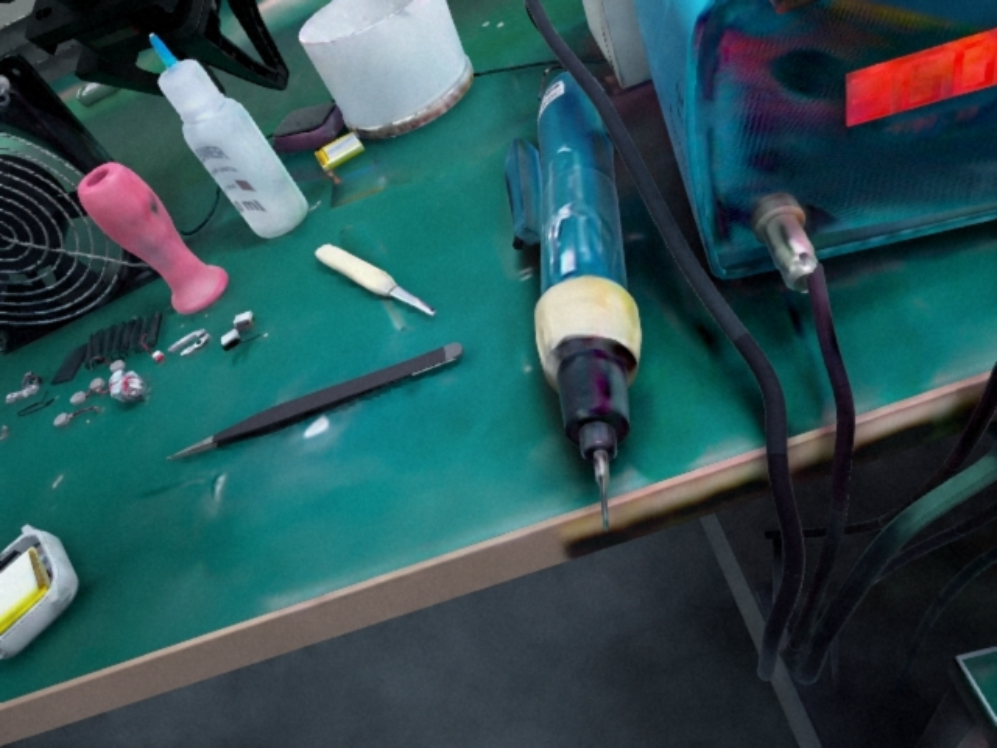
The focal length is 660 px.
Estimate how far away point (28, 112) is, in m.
0.32
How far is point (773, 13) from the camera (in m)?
0.18
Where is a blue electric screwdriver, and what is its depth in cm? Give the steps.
Location: (577, 323)
Endpoints: (536, 305), (627, 291)
Apparent span = sqrt((627 - 536)**2 + (305 - 291)**2) = 92 px
True span ~ 3.0 cm
Depth = focal length * true span / apparent span = 660 * 3.0 / 92 = 21.5 cm
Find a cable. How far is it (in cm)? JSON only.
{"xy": [944, 501], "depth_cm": 19.3}
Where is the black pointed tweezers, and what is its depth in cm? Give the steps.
Location: (271, 415)
Endpoints: (173, 459), (460, 344)
Apparent span = sqrt((460 - 173)**2 + (459 - 344)**2) = 309 px
True span ~ 13.1 cm
Depth = focal length * true span / apparent span = 660 * 13.1 / 309 = 28.0 cm
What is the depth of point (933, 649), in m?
0.59
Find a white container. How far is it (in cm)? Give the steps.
Location: (404, 64)
Endpoints: (327, 88), (454, 25)
Apparent span = sqrt((454 - 327)**2 + (88 - 25)**2) = 142 px
True span ~ 8.4 cm
Depth = focal length * true span / apparent span = 660 * 8.4 / 142 = 39.0 cm
